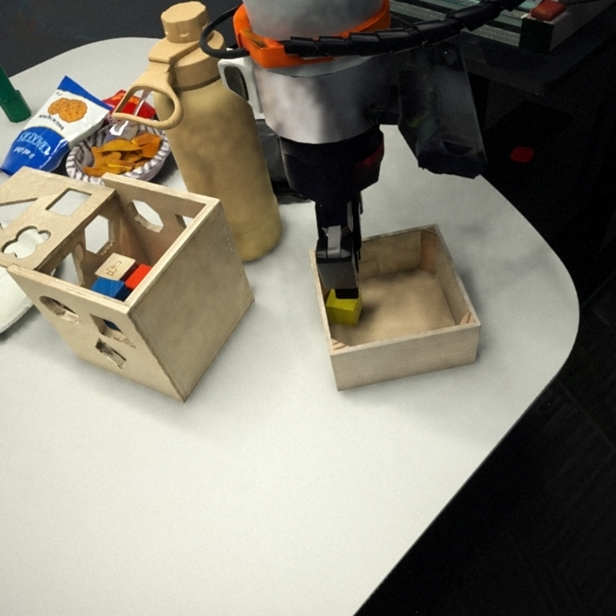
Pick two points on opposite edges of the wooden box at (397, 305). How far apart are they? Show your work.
Actual size ≈ 14.4 cm
Edge pixels: (383, 233), (412, 376)
Size in the image = √((412 − 383)² + (376 − 233)²) = 146 px
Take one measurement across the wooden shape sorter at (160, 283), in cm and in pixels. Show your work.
Actual size ≈ 23.8 cm
Edge pixels: (13, 221), (241, 318)
Size in the image = √((241 − 13)² + (318 − 221)²) = 248 px
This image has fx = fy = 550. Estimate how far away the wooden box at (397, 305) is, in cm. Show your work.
Depth = focal length × actual size ÷ size in the image = 550 × 14.4 ÷ 146 = 54.2 cm
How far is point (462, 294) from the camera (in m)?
0.488
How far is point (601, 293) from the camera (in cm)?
142.9
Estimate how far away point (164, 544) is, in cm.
44.6
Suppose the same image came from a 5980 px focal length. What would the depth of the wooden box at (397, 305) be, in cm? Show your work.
Depth = focal length × actual size ÷ size in the image = 5980 × 14.4 ÷ 146 = 589.8 cm
